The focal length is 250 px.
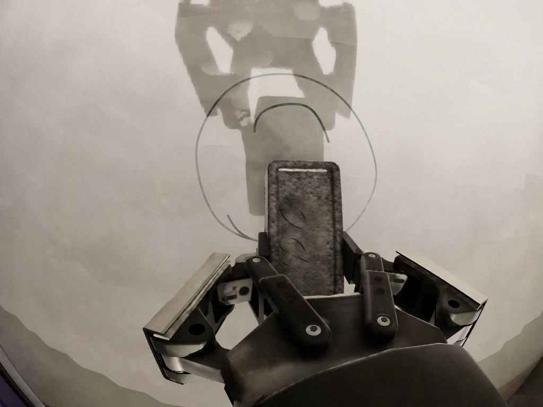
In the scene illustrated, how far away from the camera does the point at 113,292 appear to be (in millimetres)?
233

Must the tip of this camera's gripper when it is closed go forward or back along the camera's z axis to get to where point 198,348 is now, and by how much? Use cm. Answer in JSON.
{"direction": "back", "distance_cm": 10.4}

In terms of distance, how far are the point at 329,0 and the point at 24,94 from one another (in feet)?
1.177

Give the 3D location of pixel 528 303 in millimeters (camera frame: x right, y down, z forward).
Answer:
(559, 218, 294)

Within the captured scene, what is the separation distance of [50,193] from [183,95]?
0.195 m

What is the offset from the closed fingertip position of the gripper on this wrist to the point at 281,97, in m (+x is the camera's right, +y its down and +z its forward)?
(-0.014, -0.117, 0.020)

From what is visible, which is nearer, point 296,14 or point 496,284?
point 296,14

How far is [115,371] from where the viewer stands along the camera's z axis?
0.270m

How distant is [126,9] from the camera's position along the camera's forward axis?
162 mm

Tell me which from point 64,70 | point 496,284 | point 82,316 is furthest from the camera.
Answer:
point 496,284

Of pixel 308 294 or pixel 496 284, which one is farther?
pixel 496 284

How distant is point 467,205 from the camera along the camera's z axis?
0.227 metres

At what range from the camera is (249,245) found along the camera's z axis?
0.736 ft

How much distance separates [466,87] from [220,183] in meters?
0.285

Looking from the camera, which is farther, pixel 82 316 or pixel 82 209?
pixel 82 316

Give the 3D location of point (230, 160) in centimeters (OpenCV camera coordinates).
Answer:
(-3.4, -3.7, 20.5)

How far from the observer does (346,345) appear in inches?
2.80

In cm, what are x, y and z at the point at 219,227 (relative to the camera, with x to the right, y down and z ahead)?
(-4.7, 2.2, 21.9)

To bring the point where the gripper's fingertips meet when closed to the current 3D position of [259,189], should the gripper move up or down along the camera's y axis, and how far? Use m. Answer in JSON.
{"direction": "up", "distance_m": 0.040}

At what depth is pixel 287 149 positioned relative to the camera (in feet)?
0.674

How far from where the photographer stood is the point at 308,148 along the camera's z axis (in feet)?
0.675

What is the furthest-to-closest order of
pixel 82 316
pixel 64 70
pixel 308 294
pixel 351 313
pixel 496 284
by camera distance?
pixel 496 284 → pixel 82 316 → pixel 64 70 → pixel 308 294 → pixel 351 313

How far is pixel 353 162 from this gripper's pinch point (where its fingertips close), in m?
0.090

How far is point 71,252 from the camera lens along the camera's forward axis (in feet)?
0.721

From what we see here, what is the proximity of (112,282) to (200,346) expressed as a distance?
0.745ft

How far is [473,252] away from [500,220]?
0.214 feet

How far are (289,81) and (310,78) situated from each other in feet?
0.060
